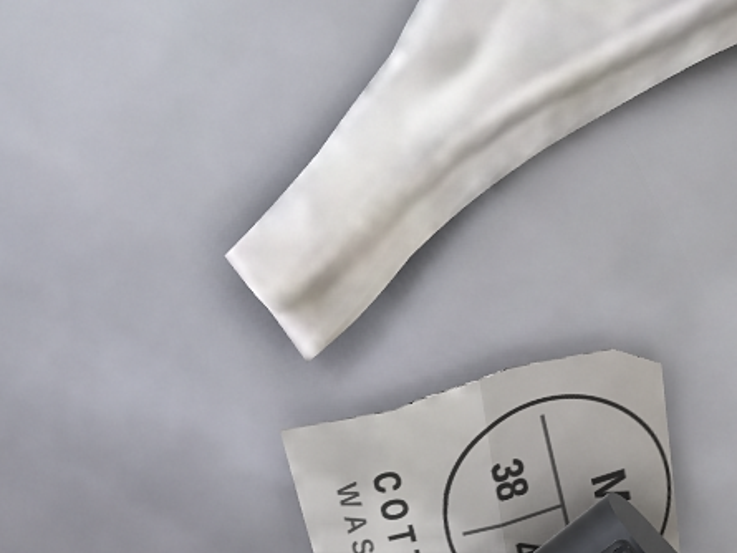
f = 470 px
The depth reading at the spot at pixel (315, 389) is 4.0 inches.
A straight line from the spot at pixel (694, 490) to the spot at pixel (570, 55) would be 4.1 inches long.
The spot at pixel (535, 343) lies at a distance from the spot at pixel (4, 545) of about 4.8 inches.
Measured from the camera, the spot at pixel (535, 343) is 4.1 inches away.
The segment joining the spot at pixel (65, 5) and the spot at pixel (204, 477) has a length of 3.8 inches.
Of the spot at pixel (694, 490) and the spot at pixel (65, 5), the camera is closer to the spot at pixel (65, 5).
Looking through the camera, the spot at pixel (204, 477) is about 4.0 inches away.
